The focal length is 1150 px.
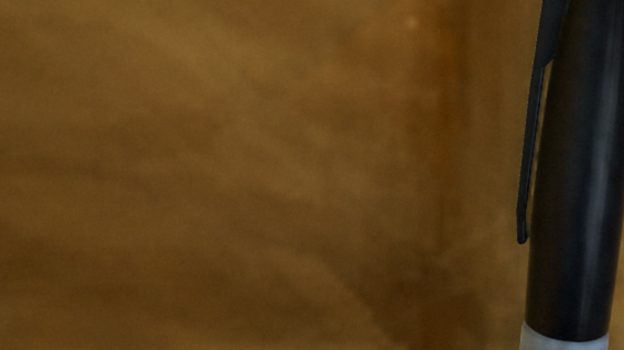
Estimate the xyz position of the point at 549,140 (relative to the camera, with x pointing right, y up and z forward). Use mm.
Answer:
(31, 5, 149)

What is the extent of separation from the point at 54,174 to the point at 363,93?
5.0cm

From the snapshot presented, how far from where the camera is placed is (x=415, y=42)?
0.18 m

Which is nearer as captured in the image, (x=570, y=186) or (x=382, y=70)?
(x=570, y=186)

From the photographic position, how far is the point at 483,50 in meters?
0.18

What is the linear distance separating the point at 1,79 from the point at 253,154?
4.0cm

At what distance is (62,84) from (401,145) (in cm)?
5.4

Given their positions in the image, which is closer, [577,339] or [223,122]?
[577,339]

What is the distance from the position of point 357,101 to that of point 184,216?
0.03 m

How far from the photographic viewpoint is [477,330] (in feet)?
0.62

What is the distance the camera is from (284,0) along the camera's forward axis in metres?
0.18

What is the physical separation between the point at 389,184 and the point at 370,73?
0.02 metres

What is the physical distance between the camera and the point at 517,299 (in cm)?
18.7

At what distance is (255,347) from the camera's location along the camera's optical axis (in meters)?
0.19

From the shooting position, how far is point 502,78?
0.18 m

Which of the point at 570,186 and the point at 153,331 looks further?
the point at 153,331

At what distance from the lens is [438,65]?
17.9 centimetres

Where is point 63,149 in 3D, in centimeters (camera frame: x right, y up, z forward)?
(-3.9, 0.4, 18.3)

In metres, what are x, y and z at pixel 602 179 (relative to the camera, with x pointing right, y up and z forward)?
(0.038, -0.001, 0.147)

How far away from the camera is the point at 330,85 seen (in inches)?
7.09

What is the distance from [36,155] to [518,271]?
0.08m
